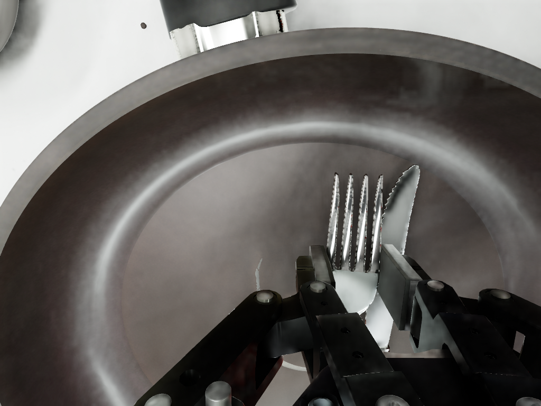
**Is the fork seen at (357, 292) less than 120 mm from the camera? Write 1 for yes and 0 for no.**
0

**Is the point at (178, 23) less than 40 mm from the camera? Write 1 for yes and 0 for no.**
0

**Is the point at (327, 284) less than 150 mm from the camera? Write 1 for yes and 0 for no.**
1

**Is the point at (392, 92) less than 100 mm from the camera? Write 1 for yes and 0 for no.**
0

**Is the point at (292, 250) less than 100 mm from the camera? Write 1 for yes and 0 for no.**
0

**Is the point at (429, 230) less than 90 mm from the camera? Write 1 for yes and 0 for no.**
0

